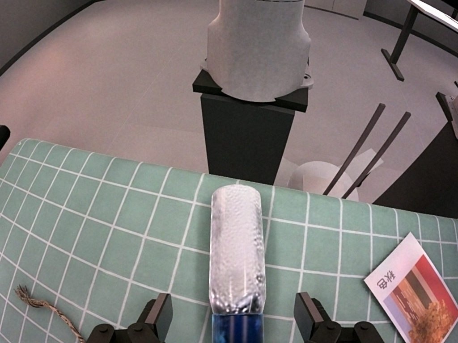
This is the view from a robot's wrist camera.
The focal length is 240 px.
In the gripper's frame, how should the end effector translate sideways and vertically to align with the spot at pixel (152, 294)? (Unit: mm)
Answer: To line the gripper up with the spot at pixel (152, 294) in its own frame, it should move 73 mm to the left and 24 mm down.
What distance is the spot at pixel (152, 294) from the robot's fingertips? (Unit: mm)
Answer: 86 mm.
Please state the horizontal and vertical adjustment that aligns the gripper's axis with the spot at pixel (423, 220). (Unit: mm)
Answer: The offset is 242 mm to the right and 25 mm up.
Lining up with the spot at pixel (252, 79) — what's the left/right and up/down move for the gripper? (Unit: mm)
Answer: 27 mm to the right and 206 mm up in the gripper's frame.
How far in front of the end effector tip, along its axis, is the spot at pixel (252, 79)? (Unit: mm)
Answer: About 157 mm.
